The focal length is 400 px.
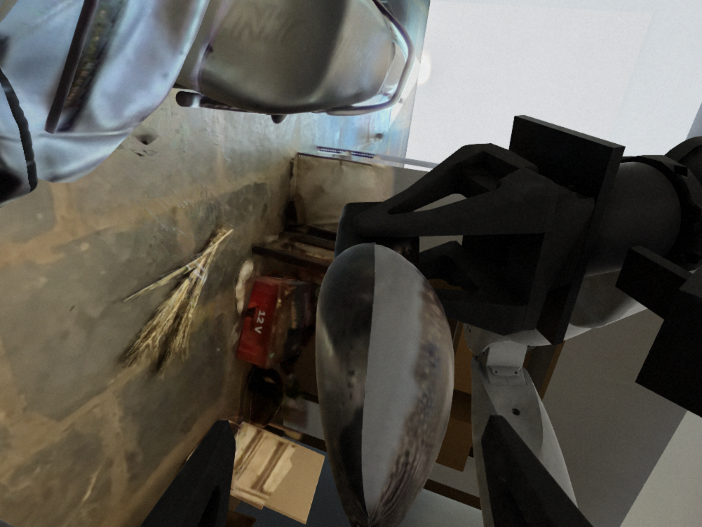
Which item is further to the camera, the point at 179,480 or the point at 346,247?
the point at 346,247

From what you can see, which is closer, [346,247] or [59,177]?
[346,247]

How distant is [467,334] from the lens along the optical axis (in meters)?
0.660

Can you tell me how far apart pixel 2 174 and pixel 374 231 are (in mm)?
248

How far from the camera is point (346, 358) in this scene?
99 mm

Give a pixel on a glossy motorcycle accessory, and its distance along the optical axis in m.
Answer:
(401, 408), 0.092 m

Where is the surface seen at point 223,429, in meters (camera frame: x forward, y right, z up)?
(0.106, -0.033, -0.044)

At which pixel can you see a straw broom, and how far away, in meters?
(150, 331), 1.826 meters

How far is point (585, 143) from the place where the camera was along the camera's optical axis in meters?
0.168

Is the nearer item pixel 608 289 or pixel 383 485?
pixel 383 485

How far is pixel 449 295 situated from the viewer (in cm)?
19.4

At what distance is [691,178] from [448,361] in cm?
17.7

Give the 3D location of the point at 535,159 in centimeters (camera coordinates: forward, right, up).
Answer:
(20.0, 9.1, 5.1)

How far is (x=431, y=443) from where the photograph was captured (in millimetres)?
97

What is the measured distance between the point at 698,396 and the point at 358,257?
123mm

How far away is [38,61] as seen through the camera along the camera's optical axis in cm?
26.5

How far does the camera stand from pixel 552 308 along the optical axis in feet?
0.672

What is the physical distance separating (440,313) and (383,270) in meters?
0.021

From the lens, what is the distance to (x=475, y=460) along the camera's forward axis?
1.796 feet
